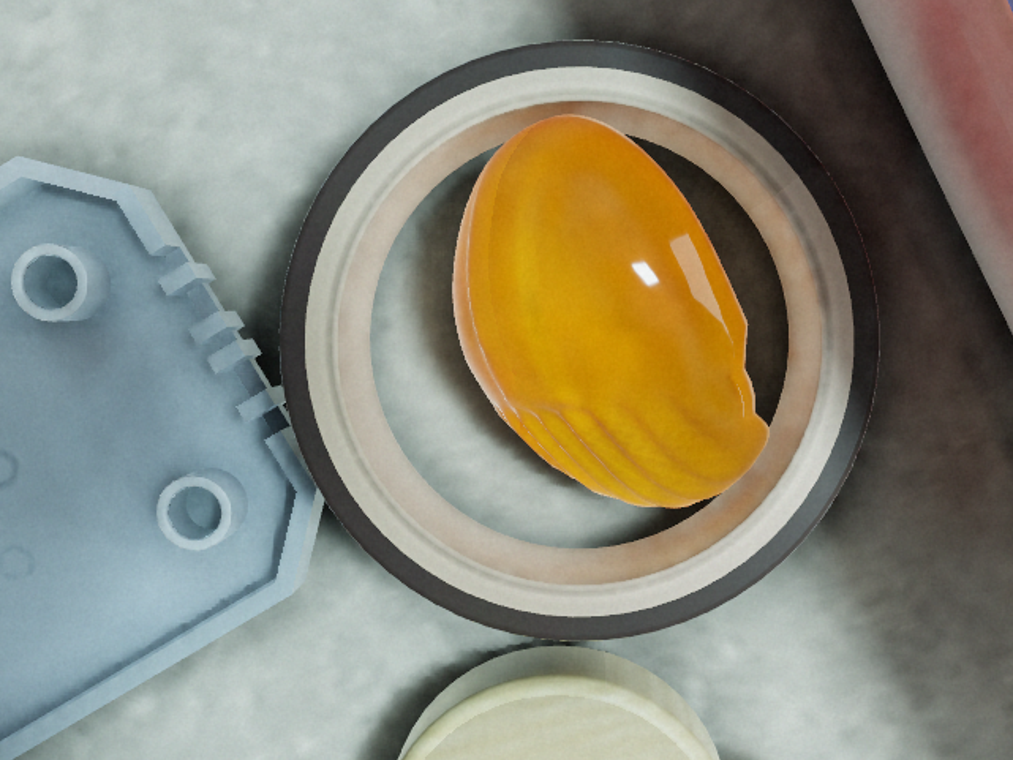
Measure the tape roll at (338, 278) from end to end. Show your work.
Actual size ≈ 4.9 cm
Edge pixels: (366, 128), (791, 552)
Apparent size = √((791 - 366)² + (552 - 128)²) = 600 px
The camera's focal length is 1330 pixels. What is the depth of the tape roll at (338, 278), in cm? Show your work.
Distance = focal length · actual size / apparent size = 1330 · 4.9 / 600 = 10.9 cm
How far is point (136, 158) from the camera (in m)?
0.124
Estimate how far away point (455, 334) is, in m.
0.126
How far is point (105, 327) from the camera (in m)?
0.122
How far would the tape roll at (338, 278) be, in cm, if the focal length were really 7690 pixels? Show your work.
Distance = focal length · actual size / apparent size = 7690 · 4.9 / 600 = 62.8 cm
